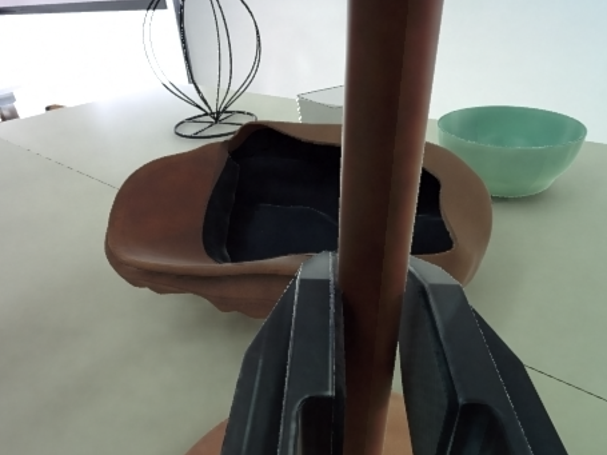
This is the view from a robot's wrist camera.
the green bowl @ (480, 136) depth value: 46.0 cm.
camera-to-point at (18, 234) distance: 40.8 cm.
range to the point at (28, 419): 22.9 cm.
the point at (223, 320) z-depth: 28.3 cm.
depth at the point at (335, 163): 38.9 cm.
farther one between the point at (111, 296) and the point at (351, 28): The point at (111, 296).
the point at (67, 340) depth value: 27.8 cm.
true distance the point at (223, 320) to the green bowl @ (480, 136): 34.5 cm.
